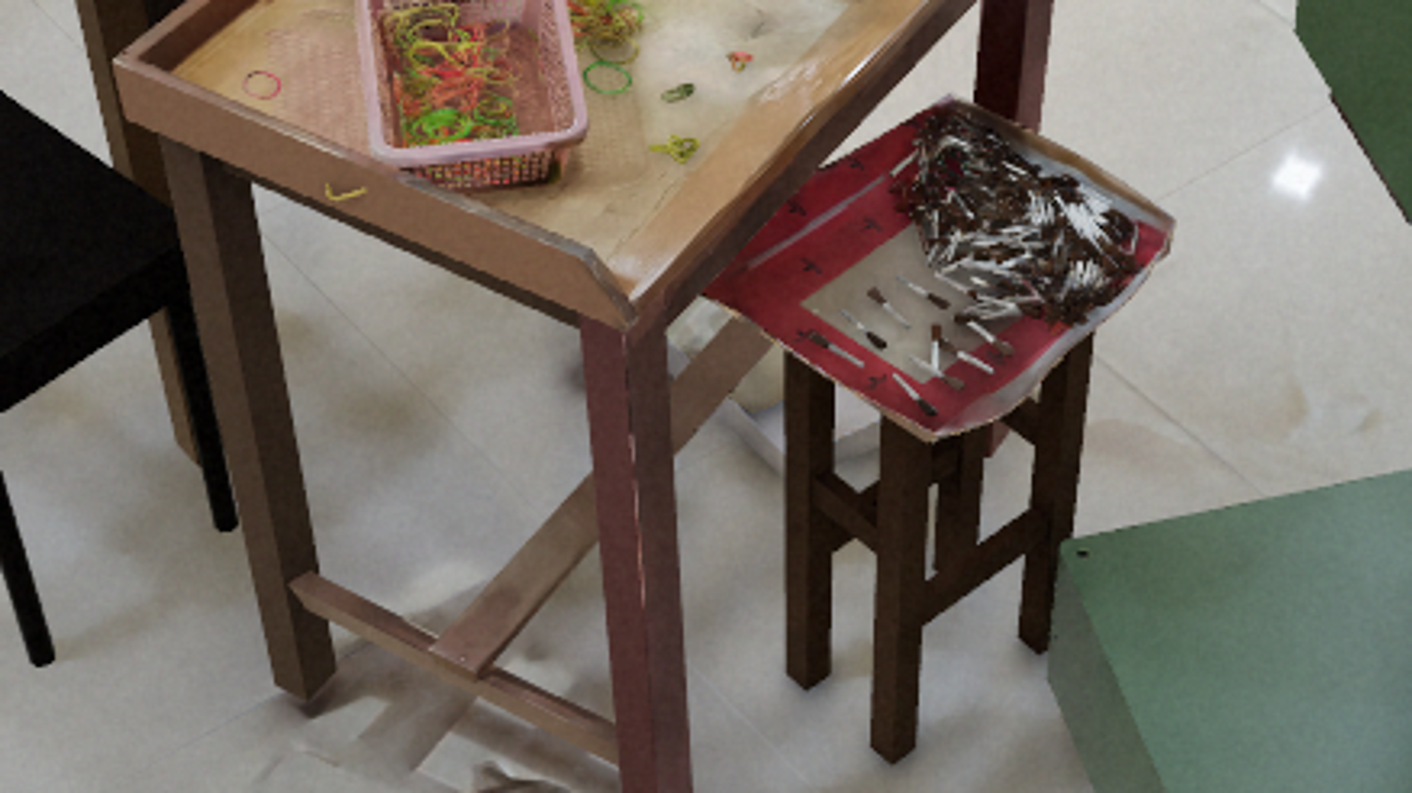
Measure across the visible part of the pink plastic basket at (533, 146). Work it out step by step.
Actual span ≈ 16.1 cm
Edges: (364, 91), (576, 67)
Span in pixels = √((576 − 364)² + (91 − 67)²) = 213 px
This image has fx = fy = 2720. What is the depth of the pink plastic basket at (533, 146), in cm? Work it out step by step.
Depth = focal length × actual span ÷ span in pixels = 2720 × 16.1 ÷ 213 = 205.6 cm
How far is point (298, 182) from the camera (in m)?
2.09
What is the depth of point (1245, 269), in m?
3.18
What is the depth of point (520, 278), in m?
2.03
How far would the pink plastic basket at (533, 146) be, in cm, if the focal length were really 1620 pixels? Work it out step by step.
Depth = focal length × actual span ÷ span in pixels = 1620 × 16.1 ÷ 213 = 122.5 cm
